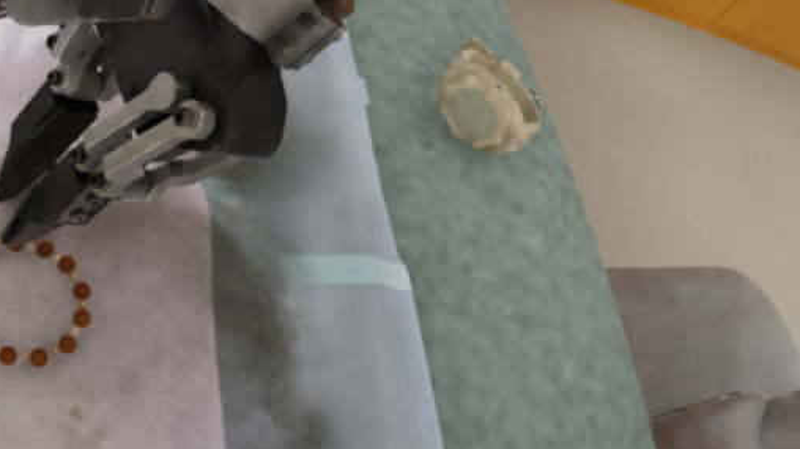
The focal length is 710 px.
the beige watch seen at (506, 111) real width: 61 millimeters.
the beige watch seen at (506, 111) camera range: 363 millimeters.
the brown bead bracelet depth value: 266 millimeters.
